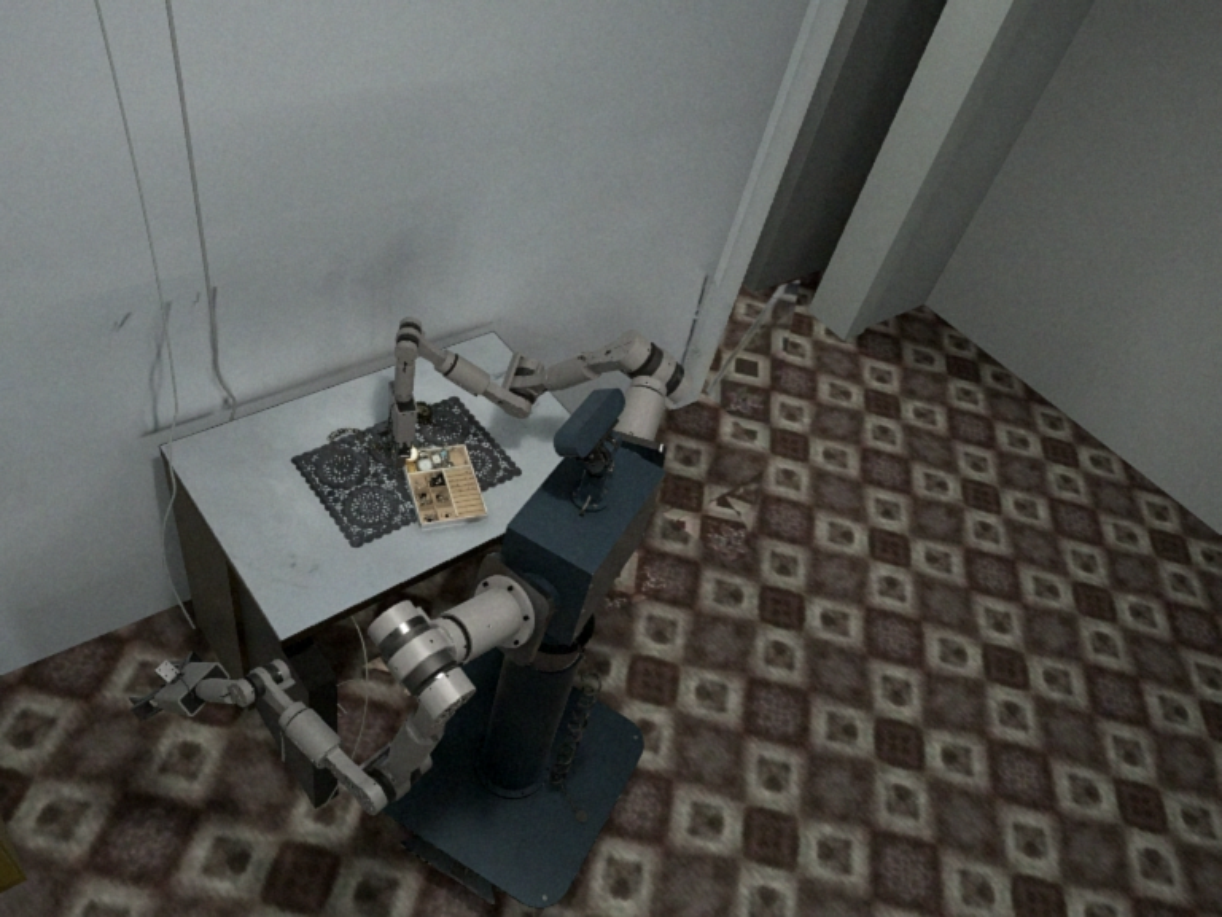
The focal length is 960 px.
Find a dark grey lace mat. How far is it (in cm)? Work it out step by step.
Pixel: (319, 473)
Opposite edges: (321, 504), (403, 470)
Size in the image = √((403 − 321)² + (504 − 470)²) = 89 px
Real size ≈ 20.7 cm
Distance from the camera = focal length × real size / size in the image = 960 × 20.7 / 89 = 223.3 cm
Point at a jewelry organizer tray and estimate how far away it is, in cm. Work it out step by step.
Pixel: (473, 502)
Opposite edges: (411, 498), (477, 479)
Size in the image = √((477 − 411)² + (498 − 479)²) = 69 px
Real size ≈ 16.5 cm
Distance from the camera = focal length × real size / size in the image = 960 × 16.5 / 69 = 229.6 cm
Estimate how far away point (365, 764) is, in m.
1.603
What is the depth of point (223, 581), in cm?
215.4
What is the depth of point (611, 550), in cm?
153.9
